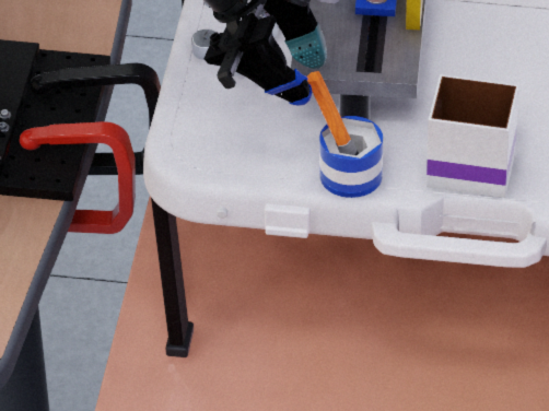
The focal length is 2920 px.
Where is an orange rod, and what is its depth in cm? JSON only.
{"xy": [336, 125], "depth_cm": 236.9}
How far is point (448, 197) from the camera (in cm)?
240.1
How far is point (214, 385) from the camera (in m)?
2.546
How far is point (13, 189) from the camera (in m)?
2.667
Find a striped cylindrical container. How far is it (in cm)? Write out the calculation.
Pixel: (360, 171)
Endpoints: (319, 156), (382, 156)
Size in the image = 382 - 319 = 63 px
True size: about 5.2 cm
Depth = focal length * true size / size in the image = 2920 * 5.2 / 63 = 241.0 cm
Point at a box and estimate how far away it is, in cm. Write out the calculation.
Pixel: (485, 109)
Endpoints: (464, 192), (479, 79)
Size in the image = sqrt((479 - 464)^2 + (192 - 79)^2) = 114 px
True size: about 9.3 cm
Depth = focal length * true size / size in the image = 2920 * 9.3 / 114 = 238.2 cm
